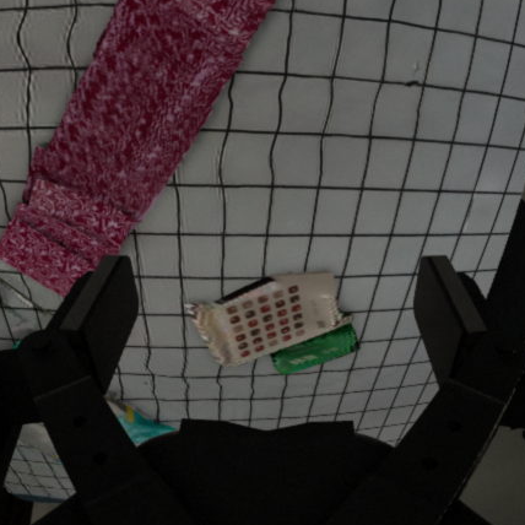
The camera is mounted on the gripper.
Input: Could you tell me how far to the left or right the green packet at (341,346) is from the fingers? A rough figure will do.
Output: Right: 6 cm.
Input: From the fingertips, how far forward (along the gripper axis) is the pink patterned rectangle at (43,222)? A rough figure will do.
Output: Approx. 20 cm.
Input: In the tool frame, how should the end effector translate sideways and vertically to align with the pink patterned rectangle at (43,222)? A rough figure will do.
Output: Left: 20 cm and down: 9 cm.
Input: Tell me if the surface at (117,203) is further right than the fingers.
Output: No.
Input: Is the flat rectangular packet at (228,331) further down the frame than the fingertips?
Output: Yes.
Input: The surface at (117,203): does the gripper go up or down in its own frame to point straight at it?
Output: Down.
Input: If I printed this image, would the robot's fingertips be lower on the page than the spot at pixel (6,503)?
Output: No.
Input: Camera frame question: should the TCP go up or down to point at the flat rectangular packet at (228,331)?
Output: Down.
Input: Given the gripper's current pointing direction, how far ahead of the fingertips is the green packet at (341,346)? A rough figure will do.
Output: Approx. 26 cm.
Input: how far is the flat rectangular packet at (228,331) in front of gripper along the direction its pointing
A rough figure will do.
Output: Approx. 24 cm.
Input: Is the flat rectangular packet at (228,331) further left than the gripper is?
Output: Yes.
